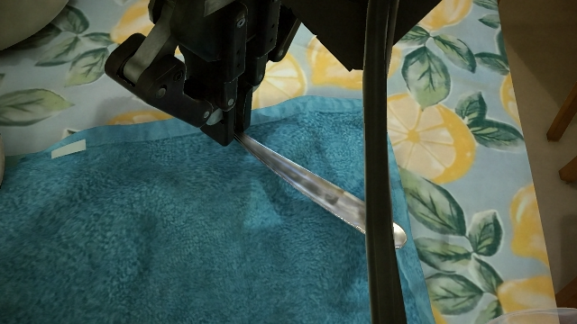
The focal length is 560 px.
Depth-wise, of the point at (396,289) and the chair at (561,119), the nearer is the point at (396,289).
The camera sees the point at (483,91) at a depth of 42.0 cm.
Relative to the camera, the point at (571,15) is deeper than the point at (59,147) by 138.2 cm.
